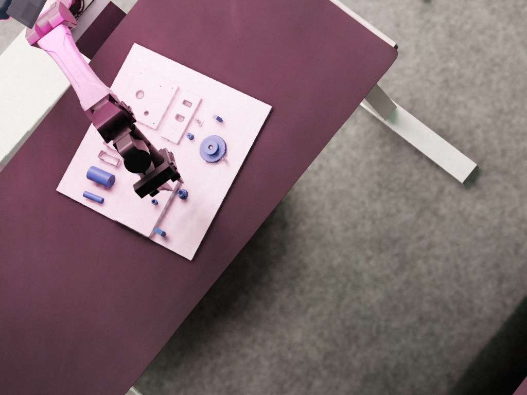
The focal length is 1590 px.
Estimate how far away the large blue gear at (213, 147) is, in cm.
339.9
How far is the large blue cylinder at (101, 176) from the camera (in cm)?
361.9
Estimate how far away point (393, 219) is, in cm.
426.1
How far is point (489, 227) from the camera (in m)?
4.169
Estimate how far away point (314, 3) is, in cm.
353.4
